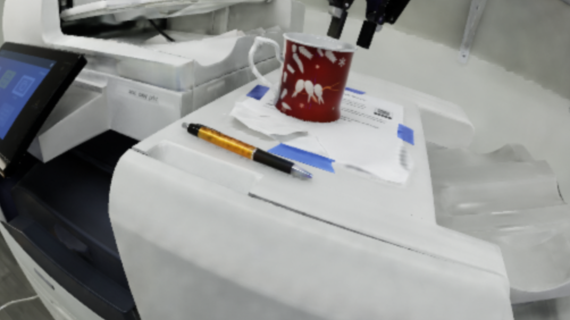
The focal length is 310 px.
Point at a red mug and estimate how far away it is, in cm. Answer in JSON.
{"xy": [312, 58], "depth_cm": 32.8}
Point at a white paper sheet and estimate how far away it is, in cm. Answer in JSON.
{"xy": [383, 153], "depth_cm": 32.7}
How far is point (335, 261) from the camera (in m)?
0.201
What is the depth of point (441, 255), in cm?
19.9
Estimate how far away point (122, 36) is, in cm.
60.3
